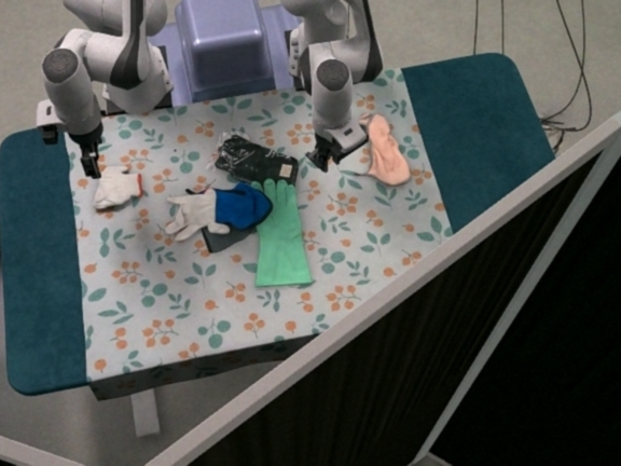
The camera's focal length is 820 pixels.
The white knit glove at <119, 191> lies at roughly 2.0 m from the camera.
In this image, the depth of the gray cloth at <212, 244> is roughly 2.0 m.
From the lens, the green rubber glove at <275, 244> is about 2.0 m away.
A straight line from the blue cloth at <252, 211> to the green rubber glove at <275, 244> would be 0.1 m long.
